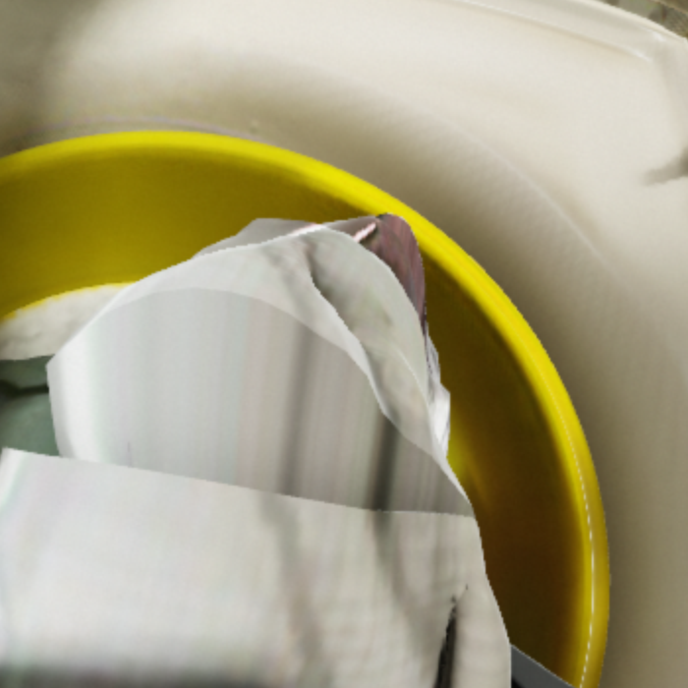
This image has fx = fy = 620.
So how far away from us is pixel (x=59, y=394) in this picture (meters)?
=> Roughly 0.088 meters.
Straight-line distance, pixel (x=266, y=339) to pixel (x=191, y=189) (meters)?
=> About 0.194 meters apart.
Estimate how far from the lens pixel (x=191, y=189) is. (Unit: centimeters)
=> Close to 25.8 centimeters.
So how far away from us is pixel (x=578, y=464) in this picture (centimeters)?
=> It's 20.0 centimeters away.
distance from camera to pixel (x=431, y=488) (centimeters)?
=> The camera is 9.1 centimeters from pixel (x=431, y=488).
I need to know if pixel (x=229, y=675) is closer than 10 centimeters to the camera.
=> yep
